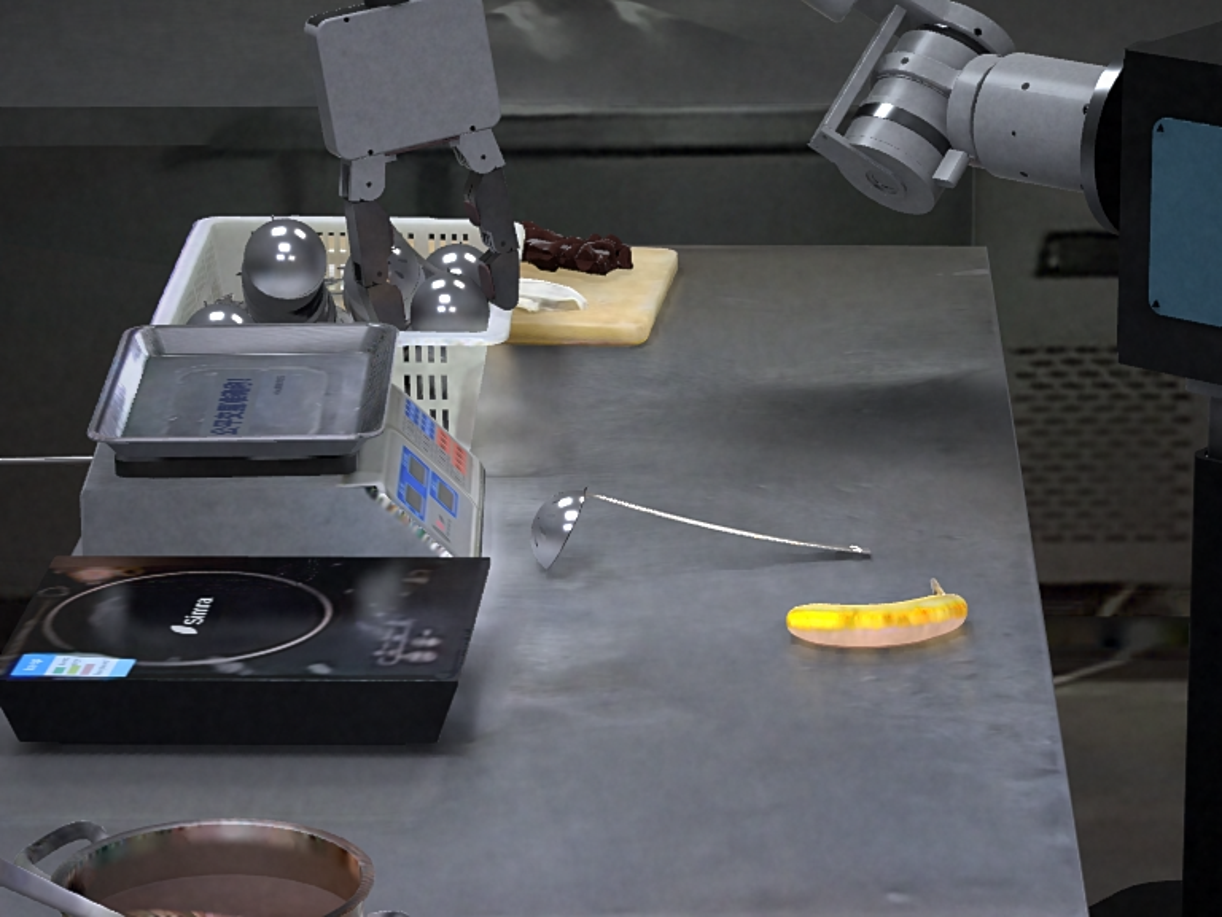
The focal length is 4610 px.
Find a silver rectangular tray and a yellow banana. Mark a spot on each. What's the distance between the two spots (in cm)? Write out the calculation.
Silver rectangular tray: at (156, 384), depth: about 388.5 cm
Yellow banana: at (923, 621), depth: about 360.7 cm
Difference in the image plane: about 65.6 cm
Depth difference = 388.5 - 360.7 = 27.8 cm
Straight-line distance = sqrt(difference in the image plane^2 + depth difference^2) = sqrt(65.6^2 + 27.8^2) = 71.2 cm
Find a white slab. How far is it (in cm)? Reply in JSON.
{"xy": [557, 298], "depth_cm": 449.1}
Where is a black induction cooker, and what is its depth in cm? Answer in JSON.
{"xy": [104, 615], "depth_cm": 351.2}
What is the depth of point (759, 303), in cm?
459.0
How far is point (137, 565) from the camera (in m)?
3.624
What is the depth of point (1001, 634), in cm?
364.1
